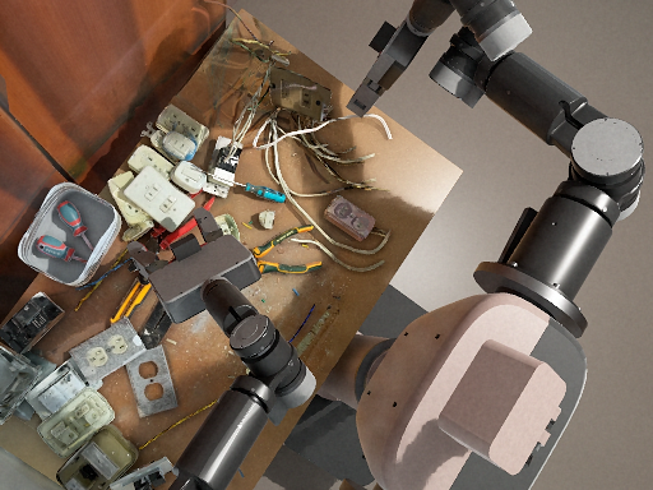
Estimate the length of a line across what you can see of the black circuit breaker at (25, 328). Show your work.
Actual size ≈ 10.3 cm
Edges: (9, 345), (53, 301)
Apparent size = √((53 − 9)² + (345 − 301)²) = 62 px
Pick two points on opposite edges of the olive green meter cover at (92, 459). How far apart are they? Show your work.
Actual size ≈ 8.0 cm
Edges: (80, 447), (113, 481)
Apparent size = √((113 − 80)² + (481 − 447)²) = 47 px
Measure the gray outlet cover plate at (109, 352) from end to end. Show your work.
Actual size ≈ 11.4 cm
Edges: (79, 368), (136, 334)
Apparent size = √((136 − 79)² + (368 − 334)²) = 66 px
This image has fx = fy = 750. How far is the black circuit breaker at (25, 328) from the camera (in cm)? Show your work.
Depth = focal length × actual size / apparent size = 750 × 10.3 / 62 = 124.6 cm
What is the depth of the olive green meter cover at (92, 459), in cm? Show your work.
Depth = focal length × actual size / apparent size = 750 × 8.0 / 47 = 127.7 cm
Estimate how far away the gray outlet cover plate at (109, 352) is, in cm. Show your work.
Depth = focal length × actual size / apparent size = 750 × 11.4 / 66 = 129.5 cm
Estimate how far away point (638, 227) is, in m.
2.391
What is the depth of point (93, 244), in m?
1.373
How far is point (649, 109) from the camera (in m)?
2.436
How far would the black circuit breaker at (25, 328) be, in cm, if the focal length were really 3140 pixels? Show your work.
Depth = focal length × actual size / apparent size = 3140 × 10.3 / 62 = 521.6 cm
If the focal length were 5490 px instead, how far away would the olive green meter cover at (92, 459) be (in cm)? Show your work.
Depth = focal length × actual size / apparent size = 5490 × 8.0 / 47 = 934.5 cm
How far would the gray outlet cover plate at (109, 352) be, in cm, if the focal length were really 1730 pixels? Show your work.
Depth = focal length × actual size / apparent size = 1730 × 11.4 / 66 = 298.8 cm
